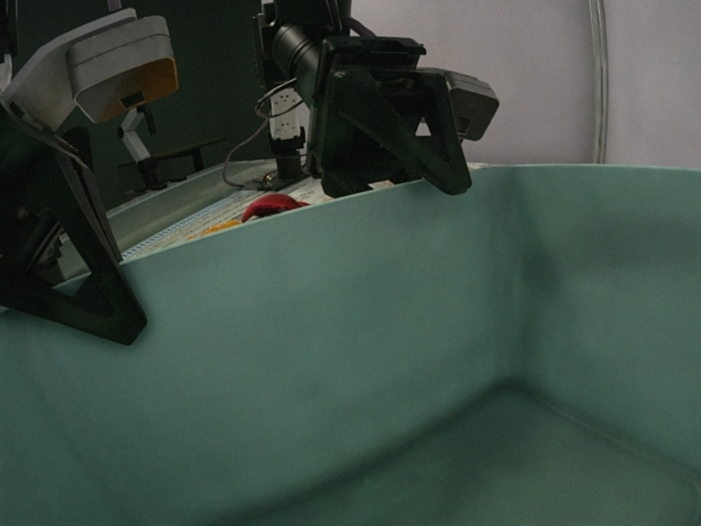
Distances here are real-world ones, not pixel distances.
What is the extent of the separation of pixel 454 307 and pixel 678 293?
122 mm

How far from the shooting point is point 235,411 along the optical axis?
0.142 m

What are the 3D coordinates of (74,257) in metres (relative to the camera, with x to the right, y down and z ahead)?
(-0.567, -0.012, 0.537)

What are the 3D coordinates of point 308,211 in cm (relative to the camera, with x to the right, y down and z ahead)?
(-1.9, -2.3, 14.9)

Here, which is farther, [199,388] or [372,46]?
[372,46]

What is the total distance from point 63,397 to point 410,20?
1047 mm

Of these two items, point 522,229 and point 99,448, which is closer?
point 99,448

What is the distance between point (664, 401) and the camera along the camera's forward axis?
105mm

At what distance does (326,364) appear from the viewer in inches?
6.23

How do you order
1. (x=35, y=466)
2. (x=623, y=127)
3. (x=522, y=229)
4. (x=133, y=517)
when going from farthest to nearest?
(x=623, y=127), (x=522, y=229), (x=133, y=517), (x=35, y=466)

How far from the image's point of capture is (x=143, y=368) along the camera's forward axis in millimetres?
124

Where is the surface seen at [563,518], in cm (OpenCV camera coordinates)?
(9.8, 11.8, 10.3)

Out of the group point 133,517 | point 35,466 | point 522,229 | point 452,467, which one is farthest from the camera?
point 522,229

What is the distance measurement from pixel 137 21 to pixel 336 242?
0.127 m

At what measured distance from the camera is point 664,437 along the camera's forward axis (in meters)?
0.103

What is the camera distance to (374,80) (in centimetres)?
15.2

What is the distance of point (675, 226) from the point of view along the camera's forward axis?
9.7cm

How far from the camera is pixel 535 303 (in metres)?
0.182

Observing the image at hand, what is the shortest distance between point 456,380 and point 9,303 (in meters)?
0.231

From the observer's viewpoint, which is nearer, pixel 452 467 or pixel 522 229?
pixel 452 467

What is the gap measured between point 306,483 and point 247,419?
0.180 ft

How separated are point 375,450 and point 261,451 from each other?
0.066m

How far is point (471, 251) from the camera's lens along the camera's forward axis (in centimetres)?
18.9
